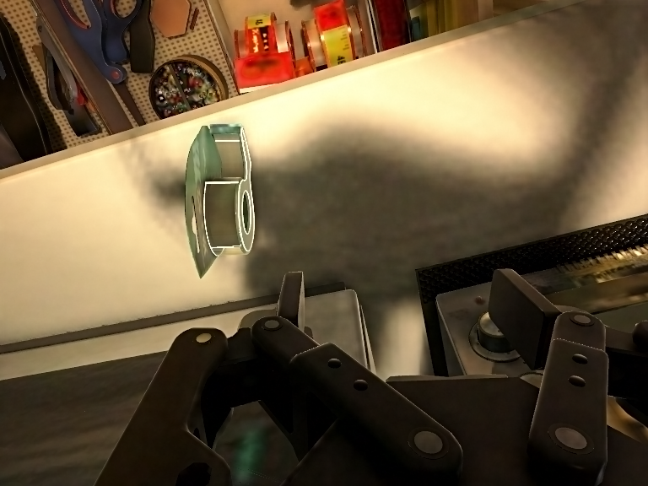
Input: How distant is the spot at pixel (x=438, y=304) from the red tape package seen at (x=261, y=67) (centimeters)?
Output: 27.5
Input: What is the depth value of the spot at pixel (x=13, y=393) (centimeters)?
Output: 33.5
Input: Is the blue scissors seen at (x=105, y=42) nearer to the point the photo was taken from than the green tape dispenser seen at (x=229, y=207)? (yes/no)
Output: no
Input: what is distance between the spot at pixel (x=295, y=23) and the blue scissors seen at (x=105, y=42)
Give it in centimeters.
Output: 20.8
Input: what depth is the red tape package seen at (x=261, y=67) at
Give it in centimeters.
Output: 38.1
